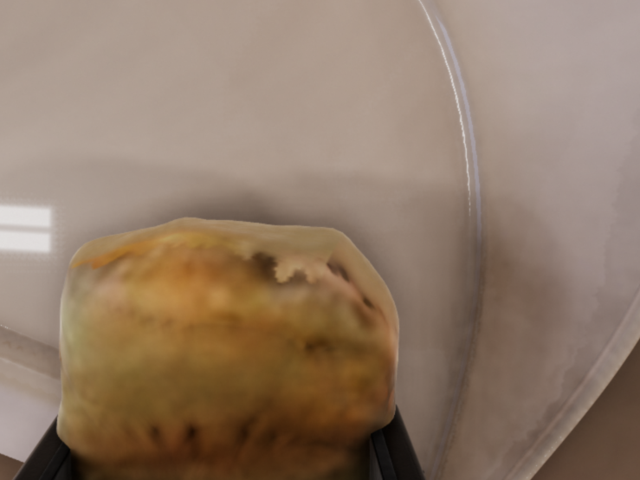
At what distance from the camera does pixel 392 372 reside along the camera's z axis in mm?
116

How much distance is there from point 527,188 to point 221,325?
0.208ft

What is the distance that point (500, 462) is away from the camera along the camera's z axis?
5.67 inches

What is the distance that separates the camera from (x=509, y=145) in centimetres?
13.8

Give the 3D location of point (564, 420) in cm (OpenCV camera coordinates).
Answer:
(4.2, 3.1, 13.1)

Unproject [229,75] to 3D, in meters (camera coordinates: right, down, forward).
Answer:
(-0.017, -0.031, 0.141)

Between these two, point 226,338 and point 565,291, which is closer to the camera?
point 226,338

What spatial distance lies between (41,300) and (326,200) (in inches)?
2.39

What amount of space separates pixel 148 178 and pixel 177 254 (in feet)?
0.134

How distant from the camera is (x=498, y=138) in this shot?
140mm

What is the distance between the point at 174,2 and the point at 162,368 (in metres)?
0.072

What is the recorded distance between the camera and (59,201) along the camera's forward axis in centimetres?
14.4

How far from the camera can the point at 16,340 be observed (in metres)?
0.149

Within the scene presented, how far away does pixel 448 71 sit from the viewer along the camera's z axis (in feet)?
0.470

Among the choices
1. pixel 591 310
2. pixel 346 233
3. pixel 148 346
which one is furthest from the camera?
pixel 346 233

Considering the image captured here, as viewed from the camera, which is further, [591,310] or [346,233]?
[346,233]

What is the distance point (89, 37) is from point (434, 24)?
2.54 inches

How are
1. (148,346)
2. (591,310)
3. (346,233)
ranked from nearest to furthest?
(148,346) < (591,310) < (346,233)

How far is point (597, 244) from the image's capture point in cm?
12.4

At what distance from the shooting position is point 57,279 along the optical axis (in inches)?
5.79

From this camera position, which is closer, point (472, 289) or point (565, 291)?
point (565, 291)

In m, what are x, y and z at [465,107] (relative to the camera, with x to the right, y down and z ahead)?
(0.028, -0.025, 0.144)
